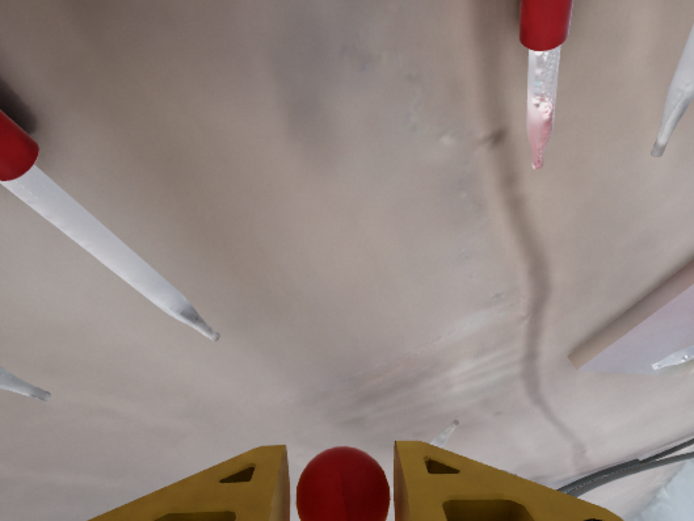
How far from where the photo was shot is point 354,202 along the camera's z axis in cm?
14.4

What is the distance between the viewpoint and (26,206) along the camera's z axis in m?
0.115

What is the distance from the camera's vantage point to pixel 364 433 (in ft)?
0.891

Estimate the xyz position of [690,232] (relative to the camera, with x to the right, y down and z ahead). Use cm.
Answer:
(14.4, -1.1, 21.4)

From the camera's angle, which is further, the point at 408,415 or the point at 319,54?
the point at 408,415

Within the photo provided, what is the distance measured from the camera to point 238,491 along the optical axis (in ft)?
0.228

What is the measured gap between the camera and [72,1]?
0.089 meters

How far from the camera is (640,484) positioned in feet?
2.424

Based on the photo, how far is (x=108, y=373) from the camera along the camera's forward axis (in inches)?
6.60

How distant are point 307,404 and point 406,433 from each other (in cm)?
8.9

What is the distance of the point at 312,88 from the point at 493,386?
0.213 meters

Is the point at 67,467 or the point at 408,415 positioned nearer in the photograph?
the point at 67,467

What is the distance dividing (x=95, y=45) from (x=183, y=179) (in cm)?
3.4

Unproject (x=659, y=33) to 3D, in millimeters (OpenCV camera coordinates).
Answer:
(79, -57, 131)

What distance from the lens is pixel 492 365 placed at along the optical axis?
0.255 m

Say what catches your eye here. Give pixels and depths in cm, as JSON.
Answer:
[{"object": "red rubber bulb", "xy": [554, 21], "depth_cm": 10.6}, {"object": "tube", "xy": [543, 110], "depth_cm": 12.8}]

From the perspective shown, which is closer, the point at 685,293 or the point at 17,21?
the point at 17,21
